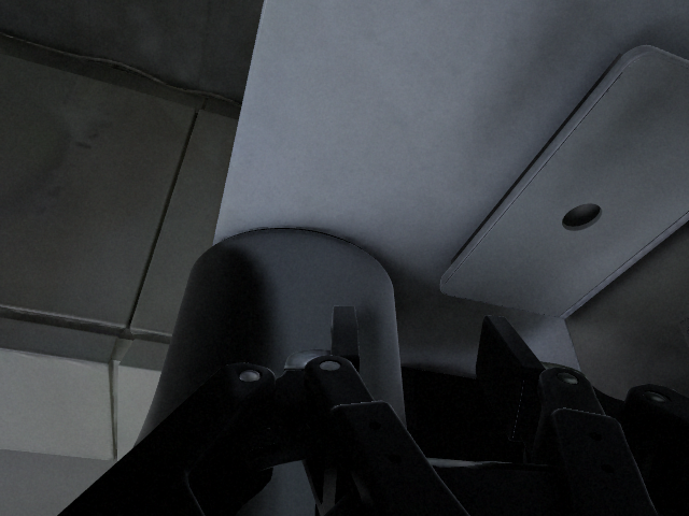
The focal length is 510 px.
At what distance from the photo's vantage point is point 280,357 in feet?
0.843

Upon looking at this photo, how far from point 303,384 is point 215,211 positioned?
0.890 metres

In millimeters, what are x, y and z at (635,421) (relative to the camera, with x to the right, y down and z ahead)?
(66, 37, 116)

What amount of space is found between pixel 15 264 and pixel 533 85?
80.4 cm

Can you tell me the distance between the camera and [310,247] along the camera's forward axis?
307 mm

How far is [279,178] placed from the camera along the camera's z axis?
28.8cm

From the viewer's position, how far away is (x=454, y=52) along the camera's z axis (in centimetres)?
22.8

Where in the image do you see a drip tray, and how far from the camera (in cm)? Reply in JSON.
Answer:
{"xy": [540, 160], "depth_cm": 25.0}

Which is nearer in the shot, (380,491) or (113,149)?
(380,491)

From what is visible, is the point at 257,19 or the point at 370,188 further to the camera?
the point at 257,19

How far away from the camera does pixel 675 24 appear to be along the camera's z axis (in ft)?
0.714

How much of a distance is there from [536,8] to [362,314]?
0.569 ft

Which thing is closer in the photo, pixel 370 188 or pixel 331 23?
pixel 331 23

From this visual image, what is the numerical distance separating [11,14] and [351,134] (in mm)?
1167

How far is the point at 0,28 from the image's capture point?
3.620 feet

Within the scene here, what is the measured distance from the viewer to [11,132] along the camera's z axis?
92.6 centimetres

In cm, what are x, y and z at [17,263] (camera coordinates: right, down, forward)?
(-49.8, 0.9, 78.3)

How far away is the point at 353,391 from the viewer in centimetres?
10.8
